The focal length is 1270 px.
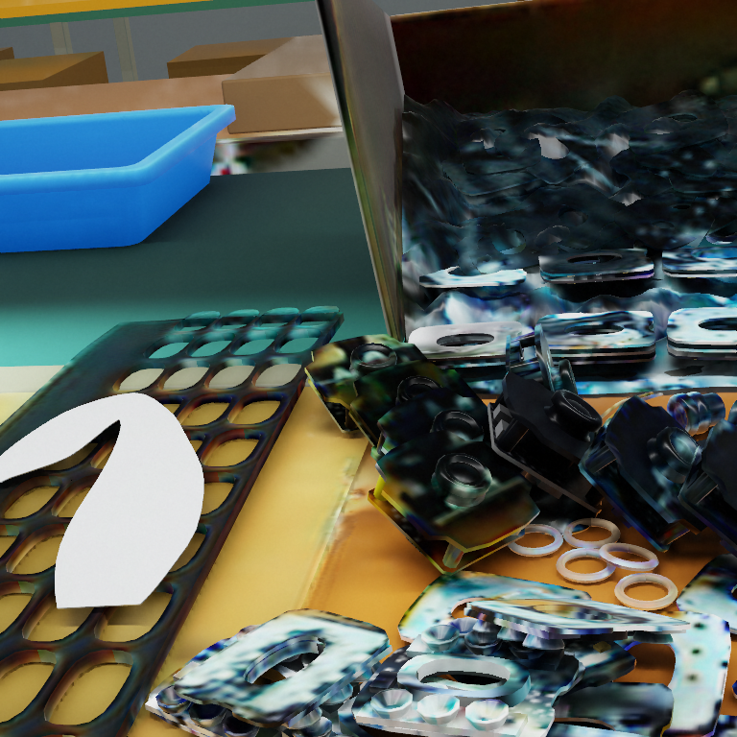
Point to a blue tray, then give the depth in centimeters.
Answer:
(118,170), 86.9 centimeters

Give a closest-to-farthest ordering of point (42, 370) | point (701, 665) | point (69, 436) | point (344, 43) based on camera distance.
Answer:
point (701, 665) < point (69, 436) < point (344, 43) < point (42, 370)

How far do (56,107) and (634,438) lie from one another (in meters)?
1.17

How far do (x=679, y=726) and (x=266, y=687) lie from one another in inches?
4.12

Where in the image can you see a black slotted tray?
[112, 361]

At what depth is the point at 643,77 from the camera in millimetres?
691

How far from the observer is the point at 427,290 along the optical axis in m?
0.60

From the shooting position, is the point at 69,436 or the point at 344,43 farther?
the point at 344,43

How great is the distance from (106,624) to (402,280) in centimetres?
27.5

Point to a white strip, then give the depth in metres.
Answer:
(111,542), 0.426 metres

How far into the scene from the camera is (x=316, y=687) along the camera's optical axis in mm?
324

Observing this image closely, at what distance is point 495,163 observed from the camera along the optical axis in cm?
65.1

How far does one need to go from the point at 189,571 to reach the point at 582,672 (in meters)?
0.14

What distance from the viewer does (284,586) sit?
405mm

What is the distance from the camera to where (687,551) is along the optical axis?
40.5 centimetres

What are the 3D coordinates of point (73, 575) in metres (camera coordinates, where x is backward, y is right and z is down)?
(-0.408, -0.095, 0.067)

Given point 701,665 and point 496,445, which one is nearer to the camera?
point 701,665

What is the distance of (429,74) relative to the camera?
730 millimetres

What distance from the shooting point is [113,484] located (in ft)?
1.53

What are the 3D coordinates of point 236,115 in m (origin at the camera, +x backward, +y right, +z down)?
(-1.166, -0.122, -0.233)
